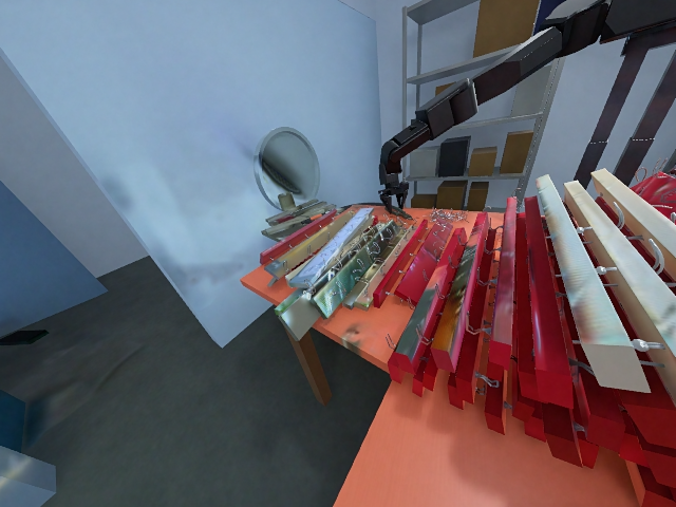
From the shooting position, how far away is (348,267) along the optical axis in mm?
467

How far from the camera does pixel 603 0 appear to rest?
0.544m

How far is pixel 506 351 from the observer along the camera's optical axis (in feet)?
0.558

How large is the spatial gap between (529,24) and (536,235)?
2.025m

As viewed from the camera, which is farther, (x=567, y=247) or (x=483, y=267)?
(x=483, y=267)

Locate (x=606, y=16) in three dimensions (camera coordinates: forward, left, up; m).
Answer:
(0.560, -0.744, 0.656)

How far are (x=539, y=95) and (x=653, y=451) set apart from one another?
2.187 meters

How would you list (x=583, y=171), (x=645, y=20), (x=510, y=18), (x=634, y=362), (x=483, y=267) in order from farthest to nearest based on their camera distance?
1. (x=510, y=18)
2. (x=583, y=171)
3. (x=645, y=20)
4. (x=483, y=267)
5. (x=634, y=362)

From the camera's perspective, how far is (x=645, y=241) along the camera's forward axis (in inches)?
8.07

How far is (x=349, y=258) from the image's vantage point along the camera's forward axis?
503 mm

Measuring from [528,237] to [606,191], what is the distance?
4.53 inches

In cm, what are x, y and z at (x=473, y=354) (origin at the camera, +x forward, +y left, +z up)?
(23.1, -15.5, -11.5)

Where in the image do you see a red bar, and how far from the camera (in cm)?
[555,356], 14.8 cm

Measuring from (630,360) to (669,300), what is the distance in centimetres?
6.8

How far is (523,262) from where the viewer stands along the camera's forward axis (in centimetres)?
29.3

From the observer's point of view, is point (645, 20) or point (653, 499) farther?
point (645, 20)

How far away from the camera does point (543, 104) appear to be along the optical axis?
1642 mm

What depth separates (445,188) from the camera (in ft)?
6.748
